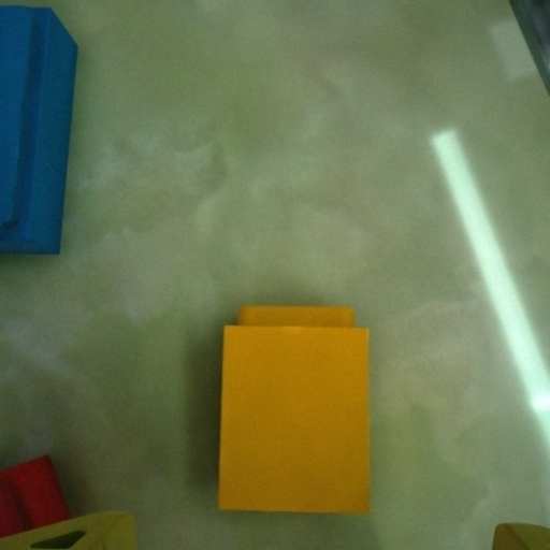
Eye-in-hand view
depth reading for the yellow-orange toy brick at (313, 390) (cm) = 12.6
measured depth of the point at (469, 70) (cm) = 16.9
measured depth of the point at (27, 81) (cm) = 15.0
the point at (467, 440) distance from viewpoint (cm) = 15.3
